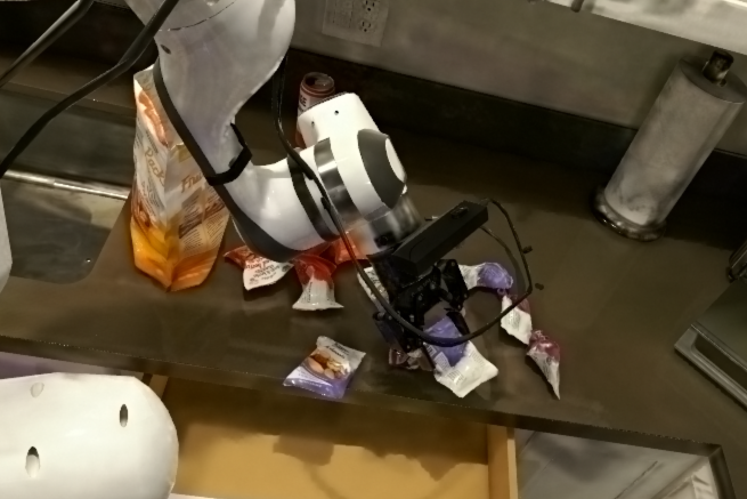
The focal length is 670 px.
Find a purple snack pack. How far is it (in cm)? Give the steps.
Pixel: (337, 368)
Endpoints: (305, 358), (348, 381)
Apparent span = sqrt((348 - 305)^2 + (381 - 358)^2) = 49 px
Actual span: about 6.5 cm
Distance from the camera = focal length * actual span / apparent span = 670 * 6.5 / 49 = 88.9 cm
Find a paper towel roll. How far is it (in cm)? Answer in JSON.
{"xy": [699, 117], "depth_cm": 108.6}
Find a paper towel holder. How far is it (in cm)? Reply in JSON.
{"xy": [640, 236], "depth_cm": 127.0}
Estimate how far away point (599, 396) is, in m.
1.016
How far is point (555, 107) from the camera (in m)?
1.304
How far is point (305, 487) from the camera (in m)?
0.990
